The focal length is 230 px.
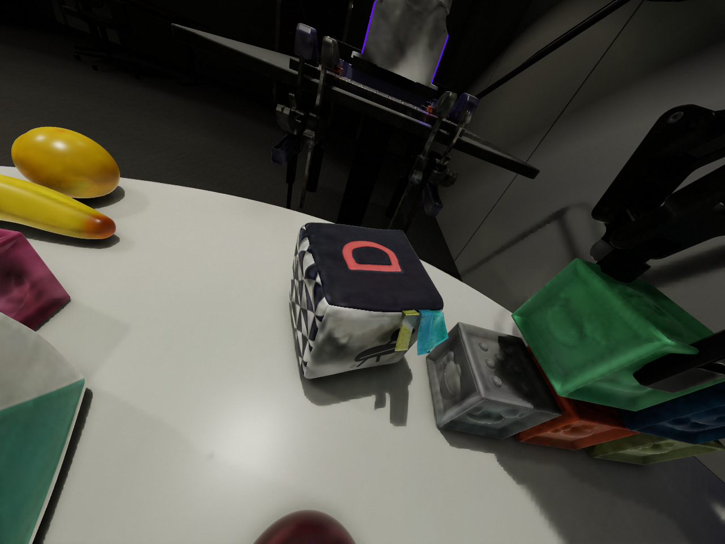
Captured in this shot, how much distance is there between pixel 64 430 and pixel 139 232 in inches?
6.61

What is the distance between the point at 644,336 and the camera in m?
0.096

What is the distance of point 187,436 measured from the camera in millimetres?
120

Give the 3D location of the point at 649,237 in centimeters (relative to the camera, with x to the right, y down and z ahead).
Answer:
(14.2, -1.7, 11.4)

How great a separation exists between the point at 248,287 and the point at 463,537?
0.215 meters

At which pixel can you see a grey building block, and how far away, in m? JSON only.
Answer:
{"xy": [465, 382], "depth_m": 0.150}

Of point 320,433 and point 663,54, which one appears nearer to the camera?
point 320,433

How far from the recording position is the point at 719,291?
0.591 metres

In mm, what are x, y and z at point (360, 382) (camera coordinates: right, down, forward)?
(-1, 81, 169)

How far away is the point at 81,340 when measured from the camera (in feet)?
0.448

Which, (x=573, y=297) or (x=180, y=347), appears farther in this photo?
(x=180, y=347)

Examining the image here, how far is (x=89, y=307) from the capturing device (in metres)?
0.151

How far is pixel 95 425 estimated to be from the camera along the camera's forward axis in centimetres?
11.3

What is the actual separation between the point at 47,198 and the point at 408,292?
0.885ft

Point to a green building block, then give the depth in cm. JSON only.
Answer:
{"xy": [634, 320], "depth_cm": 9.9}

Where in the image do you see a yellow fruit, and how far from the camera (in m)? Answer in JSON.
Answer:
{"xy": [45, 154], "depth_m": 0.181}

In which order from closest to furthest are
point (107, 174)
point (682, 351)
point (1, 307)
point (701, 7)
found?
1. point (682, 351)
2. point (1, 307)
3. point (107, 174)
4. point (701, 7)

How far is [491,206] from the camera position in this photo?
158.5cm

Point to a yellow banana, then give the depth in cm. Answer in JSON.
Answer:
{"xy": [28, 208], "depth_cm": 16.4}

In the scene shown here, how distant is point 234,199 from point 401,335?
0.910 feet

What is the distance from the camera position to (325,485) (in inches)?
4.82
